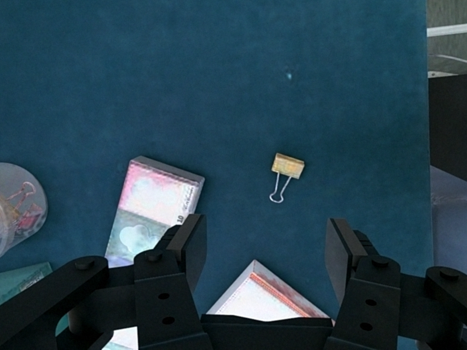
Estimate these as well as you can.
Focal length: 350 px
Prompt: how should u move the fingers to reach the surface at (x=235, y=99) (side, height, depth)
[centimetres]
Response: Left: 3.5 centimetres, then up: 5.0 centimetres, then forward: 25.5 centimetres.

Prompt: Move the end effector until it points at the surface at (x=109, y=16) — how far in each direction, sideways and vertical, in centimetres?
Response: Left: 16.6 centimetres, then up: 13.5 centimetres.

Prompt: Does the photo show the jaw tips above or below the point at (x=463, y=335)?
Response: Above.

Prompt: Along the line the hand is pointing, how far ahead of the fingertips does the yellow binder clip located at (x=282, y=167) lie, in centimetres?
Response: 24.3 centimetres.

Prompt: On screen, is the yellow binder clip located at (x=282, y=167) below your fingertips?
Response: No.

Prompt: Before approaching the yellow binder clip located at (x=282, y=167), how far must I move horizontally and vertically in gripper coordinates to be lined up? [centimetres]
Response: Right: 1.7 centimetres, then down: 2.3 centimetres.

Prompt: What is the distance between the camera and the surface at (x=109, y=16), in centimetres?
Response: 37.2 centimetres.

